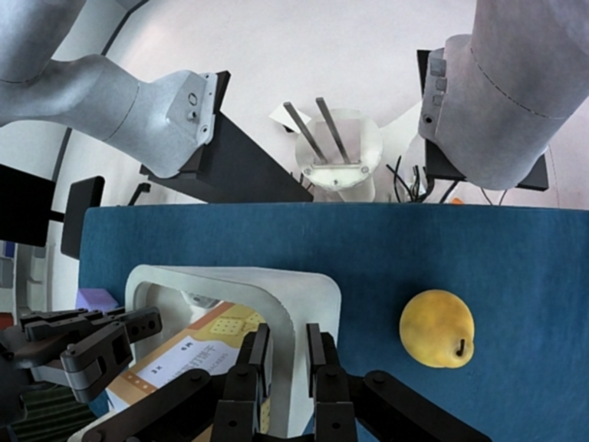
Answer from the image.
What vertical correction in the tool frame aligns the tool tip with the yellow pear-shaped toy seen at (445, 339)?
down: 3.2cm
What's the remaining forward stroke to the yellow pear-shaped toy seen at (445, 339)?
3.0cm
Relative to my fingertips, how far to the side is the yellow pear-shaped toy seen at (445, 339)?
right: 12.0cm
